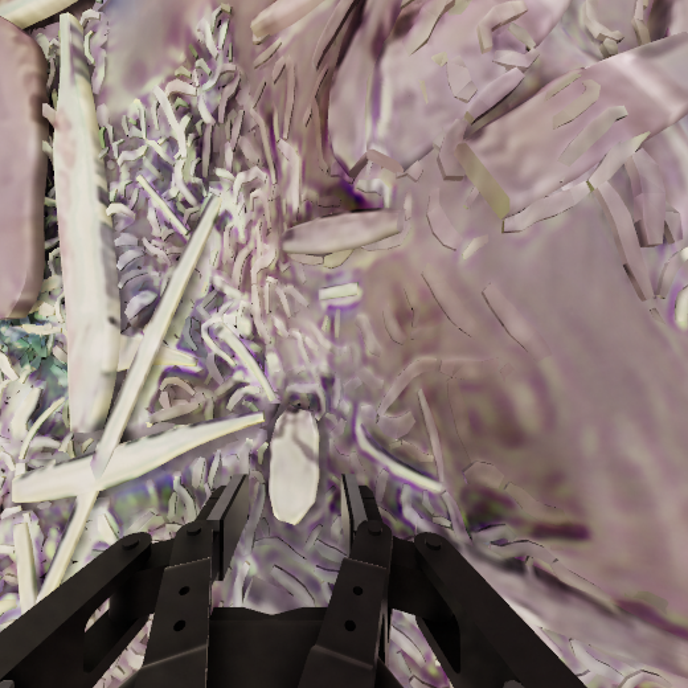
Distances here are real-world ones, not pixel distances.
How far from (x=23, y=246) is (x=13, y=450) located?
0.126 m

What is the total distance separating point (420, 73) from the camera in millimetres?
100

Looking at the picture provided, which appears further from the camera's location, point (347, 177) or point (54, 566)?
point (54, 566)

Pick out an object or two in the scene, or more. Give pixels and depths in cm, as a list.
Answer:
- pale wood chunk (291,491): 17.4 cm
- pale wood offcut (86,196): 15.7 cm

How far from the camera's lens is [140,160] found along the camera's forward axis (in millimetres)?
163

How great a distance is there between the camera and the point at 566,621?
0.163 metres

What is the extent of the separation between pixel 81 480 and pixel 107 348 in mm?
76

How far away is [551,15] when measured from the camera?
0.095 meters

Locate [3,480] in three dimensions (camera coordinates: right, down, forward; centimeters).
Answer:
(-20.4, 7.9, 16.5)

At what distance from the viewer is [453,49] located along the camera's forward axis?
3.86 inches

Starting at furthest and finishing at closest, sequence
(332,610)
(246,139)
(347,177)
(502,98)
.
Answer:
(246,139) → (347,177) → (502,98) → (332,610)

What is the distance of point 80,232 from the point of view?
158 millimetres

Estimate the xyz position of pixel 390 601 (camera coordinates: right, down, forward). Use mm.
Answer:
(13, 81, 106)

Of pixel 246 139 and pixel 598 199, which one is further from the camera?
pixel 246 139

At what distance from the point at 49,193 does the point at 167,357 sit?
0.467 feet

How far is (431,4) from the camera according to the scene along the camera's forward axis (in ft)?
0.308

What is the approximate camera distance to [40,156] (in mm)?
159
